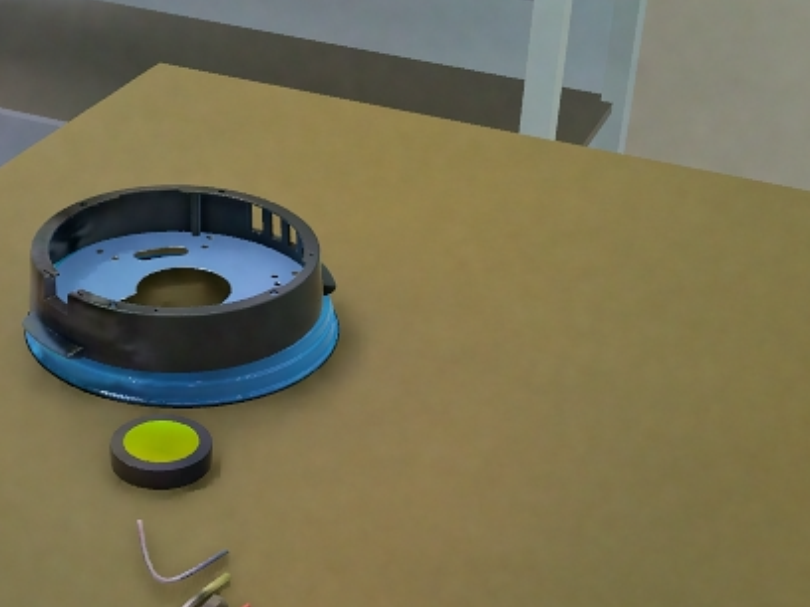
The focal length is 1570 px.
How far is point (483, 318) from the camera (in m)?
1.254
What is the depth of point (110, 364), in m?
1.099
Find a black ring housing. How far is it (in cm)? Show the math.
Pixel: (229, 213)
Edges: (30, 278), (333, 278)
Size in pixels = 333 - 30 = 303 px
Real size ≈ 23.0 cm
Distance from the camera = focal length * real size / size in pixels = 1570 * 23.0 / 303 = 119.2 cm
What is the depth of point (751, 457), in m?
1.104
